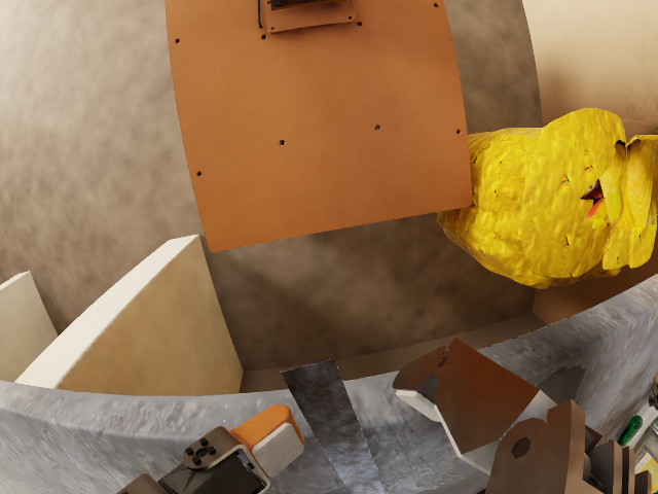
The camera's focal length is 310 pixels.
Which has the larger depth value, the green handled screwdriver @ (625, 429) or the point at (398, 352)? point at (398, 352)
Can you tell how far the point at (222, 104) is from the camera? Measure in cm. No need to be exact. 52
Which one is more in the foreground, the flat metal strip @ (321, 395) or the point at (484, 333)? flat metal strip @ (321, 395)
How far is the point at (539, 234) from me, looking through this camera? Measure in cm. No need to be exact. 46
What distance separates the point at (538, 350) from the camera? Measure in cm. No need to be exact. 18
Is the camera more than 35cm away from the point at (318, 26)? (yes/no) yes
